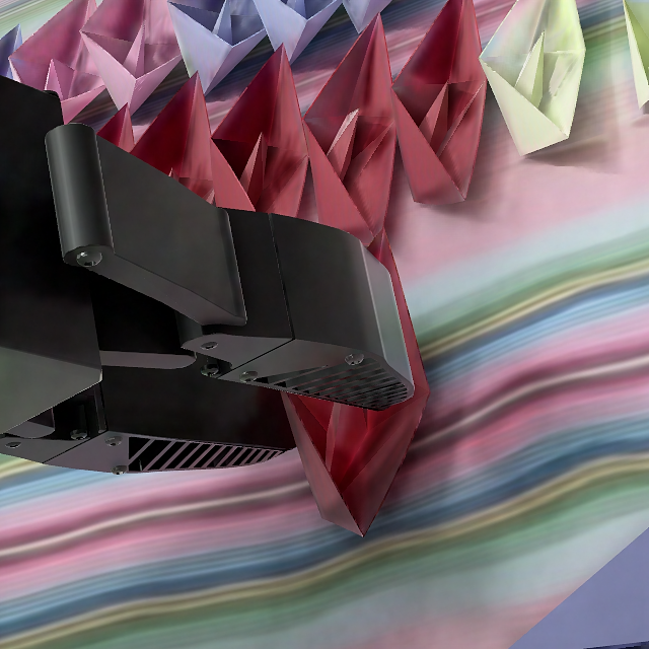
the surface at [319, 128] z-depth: 53.4 centimetres
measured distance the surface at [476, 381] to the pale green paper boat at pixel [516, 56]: 12.6 centimetres
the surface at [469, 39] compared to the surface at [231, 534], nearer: The surface at [231, 534]
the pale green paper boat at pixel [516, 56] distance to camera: 52.5 centimetres
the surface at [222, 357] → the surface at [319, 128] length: 18.5 centimetres
